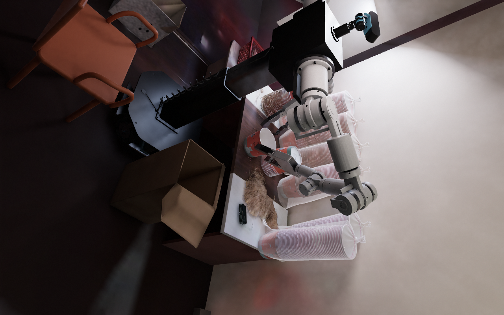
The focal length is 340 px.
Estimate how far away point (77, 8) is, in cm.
121.8
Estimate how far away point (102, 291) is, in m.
1.78
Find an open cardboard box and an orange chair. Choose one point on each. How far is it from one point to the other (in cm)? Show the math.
Open cardboard box: at (156, 189), depth ≈ 170.1 cm
Orange chair: at (80, 47), depth ≈ 157.2 cm
Difference in the image plane ≈ 73.1 cm
Depth difference = 170.1 − 157.2 = 12.9 cm
Straight-line distance = √(difference in the image plane² + depth difference²) = √(73.1² + 12.9²) = 74.2 cm
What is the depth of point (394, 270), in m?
1.69
